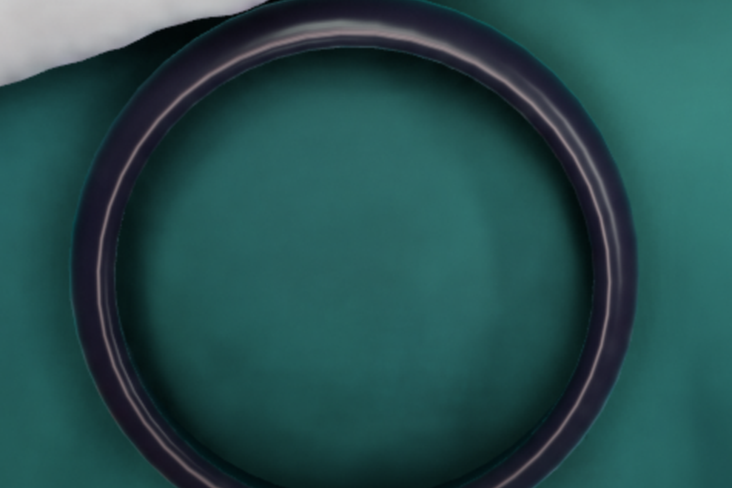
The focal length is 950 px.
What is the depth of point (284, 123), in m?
0.14
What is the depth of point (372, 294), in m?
0.14
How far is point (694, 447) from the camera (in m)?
0.15
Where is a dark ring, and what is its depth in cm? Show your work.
Location: (396, 23)
Endpoints: (69, 270), (639, 270)
Size in the image = 639 − 69 = 570 px
Real size ≈ 7.7 cm
Distance = focal length × real size ÷ size in the image = 950 × 7.7 ÷ 570 = 12.8 cm
